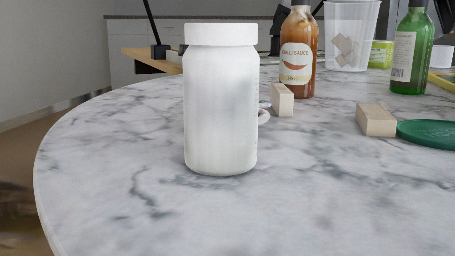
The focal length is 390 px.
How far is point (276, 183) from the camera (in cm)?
24.1
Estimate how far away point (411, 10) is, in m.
0.526
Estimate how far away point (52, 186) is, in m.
0.234
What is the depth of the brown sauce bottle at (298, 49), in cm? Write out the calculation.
Actual size ≈ 4.8 cm
Edge pixels: (279, 48), (317, 50)
Size in pixels = √((317 - 279)² + (50 - 48)²) = 38 px
Distance = focal length × actual size / size in pixels = 390 × 4.8 / 38 = 49.3 cm
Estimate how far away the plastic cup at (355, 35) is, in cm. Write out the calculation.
Actual size ≈ 9.6 cm
Edge pixels: (324, 35), (373, 35)
Size in pixels = 373 - 324 = 49 px
Distance = focal length × actual size / size in pixels = 390 × 9.6 / 49 = 76.4 cm
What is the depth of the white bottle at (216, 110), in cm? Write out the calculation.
Actual size ≈ 4.8 cm
Edge pixels: (183, 110), (258, 110)
Size in pixels = 258 - 183 = 75 px
Distance = focal length × actual size / size in pixels = 390 × 4.8 / 75 = 25.0 cm
